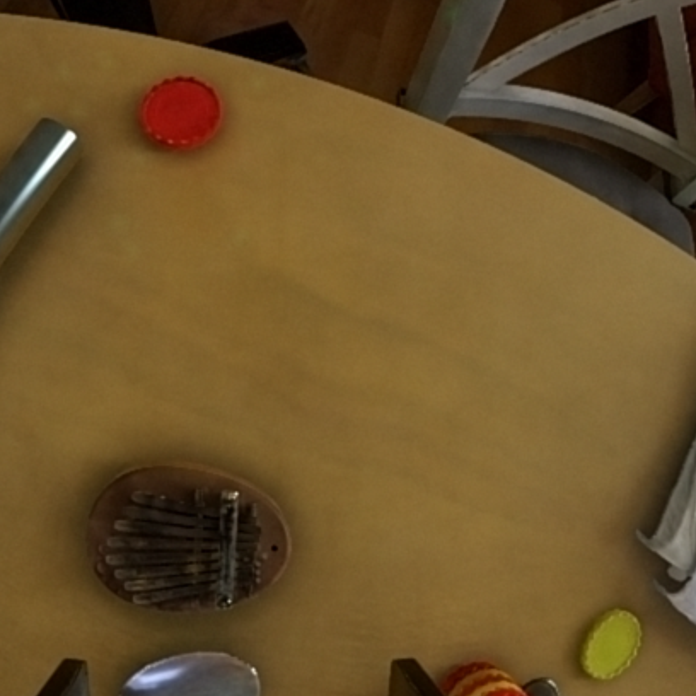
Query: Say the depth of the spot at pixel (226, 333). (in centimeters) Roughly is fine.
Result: 20 centimeters or so.
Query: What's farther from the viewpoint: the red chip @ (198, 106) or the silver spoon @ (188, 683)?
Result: The red chip is farther.
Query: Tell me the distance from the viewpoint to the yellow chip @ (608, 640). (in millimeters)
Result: 212 millimeters.
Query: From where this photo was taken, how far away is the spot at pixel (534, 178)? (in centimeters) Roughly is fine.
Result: Estimated at 23 centimeters.
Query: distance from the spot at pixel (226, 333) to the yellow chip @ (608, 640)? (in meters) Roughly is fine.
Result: About 0.21 meters, straight-line.
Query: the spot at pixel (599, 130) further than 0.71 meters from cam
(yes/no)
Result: no
